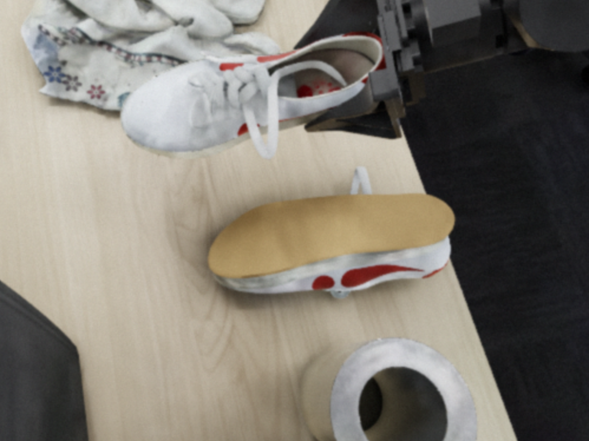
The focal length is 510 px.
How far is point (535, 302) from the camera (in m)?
1.38
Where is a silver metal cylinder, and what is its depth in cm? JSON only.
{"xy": [417, 387], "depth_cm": 39.0}
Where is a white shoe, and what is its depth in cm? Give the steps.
Pixel: (326, 229)
Opposite edges: (209, 266), (450, 208)
Size in pixels = √((450 - 209)² + (266 - 208)²) = 248 px
Real size ≈ 23.7 cm
Distance = focal length × real size / size in pixels = 510 × 23.7 / 248 = 48.7 cm
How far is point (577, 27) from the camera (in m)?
0.27
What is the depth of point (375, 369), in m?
0.36
